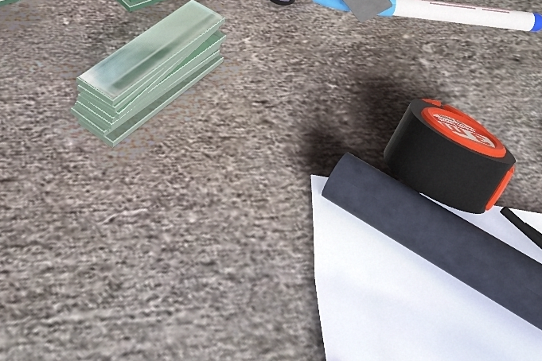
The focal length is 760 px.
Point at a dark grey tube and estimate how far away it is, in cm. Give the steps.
Location: (423, 215)
Opposite edges: (436, 266), (465, 219)
Size in pixels = sqrt((465 - 436)**2 + (266 - 219)**2) = 55 px
Real size ~ 3.1 cm
Distance from the camera = focal length * real size / size in pixels = 760 * 3.1 / 55 = 42.8 cm
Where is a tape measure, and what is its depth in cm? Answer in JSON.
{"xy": [429, 137], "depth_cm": 43.1}
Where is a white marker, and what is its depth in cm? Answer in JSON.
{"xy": [436, 10], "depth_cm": 44.3}
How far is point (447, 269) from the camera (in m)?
0.42
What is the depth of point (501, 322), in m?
0.41
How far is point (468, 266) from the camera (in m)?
0.41
